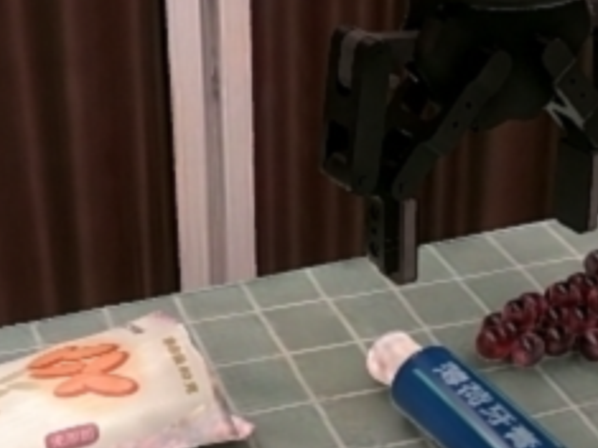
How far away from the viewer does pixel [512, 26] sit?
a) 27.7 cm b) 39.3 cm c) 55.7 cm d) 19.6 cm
c
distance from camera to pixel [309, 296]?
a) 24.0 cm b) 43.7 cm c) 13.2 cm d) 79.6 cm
d
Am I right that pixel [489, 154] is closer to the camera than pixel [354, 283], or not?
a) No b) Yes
a
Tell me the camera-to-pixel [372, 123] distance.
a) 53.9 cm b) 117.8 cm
a
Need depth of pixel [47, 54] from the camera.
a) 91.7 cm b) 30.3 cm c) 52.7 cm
a
